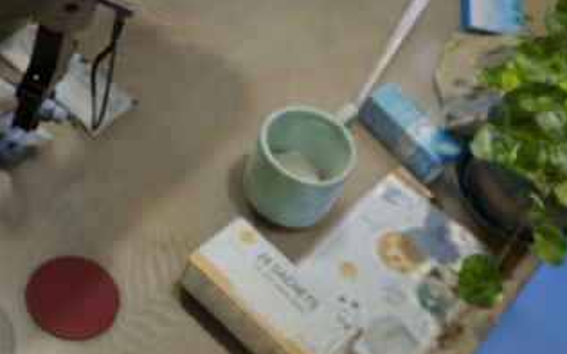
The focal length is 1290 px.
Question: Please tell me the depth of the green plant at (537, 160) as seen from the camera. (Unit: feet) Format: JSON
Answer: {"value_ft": 4.1}

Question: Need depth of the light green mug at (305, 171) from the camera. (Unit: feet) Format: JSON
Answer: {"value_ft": 4.5}

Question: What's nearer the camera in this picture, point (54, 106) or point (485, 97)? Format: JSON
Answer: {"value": "point (54, 106)"}

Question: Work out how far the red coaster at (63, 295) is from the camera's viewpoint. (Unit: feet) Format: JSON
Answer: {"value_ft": 3.9}

